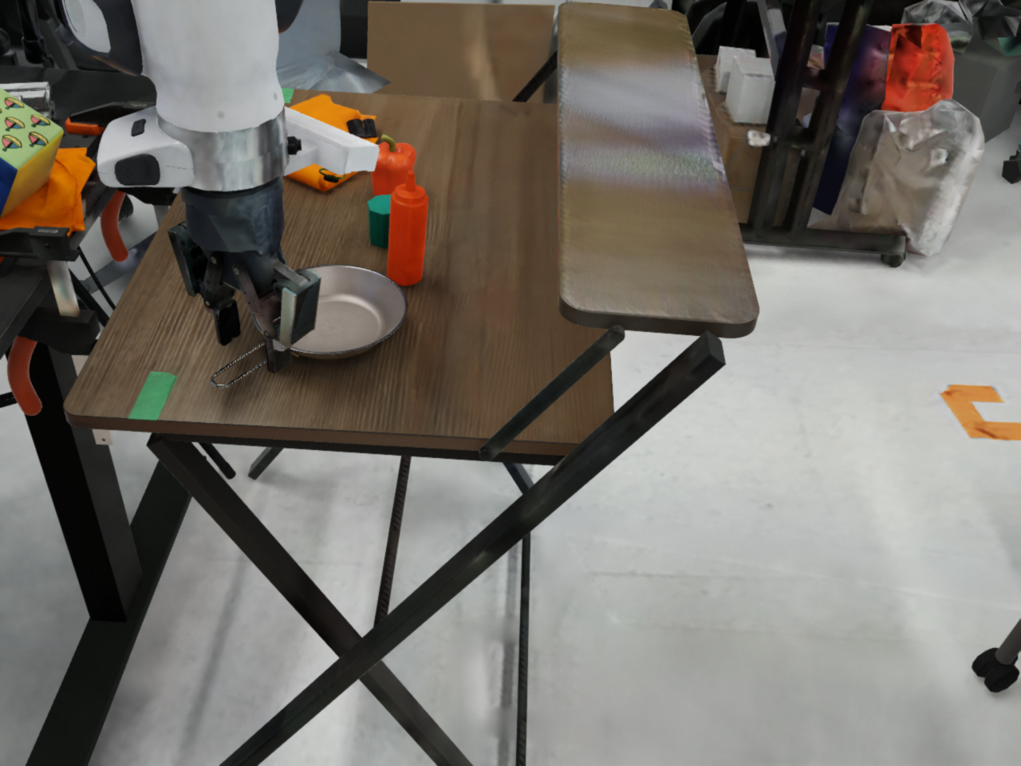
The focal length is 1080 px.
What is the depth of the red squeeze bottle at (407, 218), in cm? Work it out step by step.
Actual size ~ 11.3 cm
Opposite edges: (404, 285), (410, 170)
Size in the image = sqrt((410 - 404)**2 + (285 - 170)**2) = 115 px
Distance from the camera = focal length * actual size / size in the image = 1080 * 11.3 / 115 = 106.1 cm
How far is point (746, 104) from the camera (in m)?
2.357
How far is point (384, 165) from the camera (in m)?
1.110
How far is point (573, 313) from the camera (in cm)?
79.0
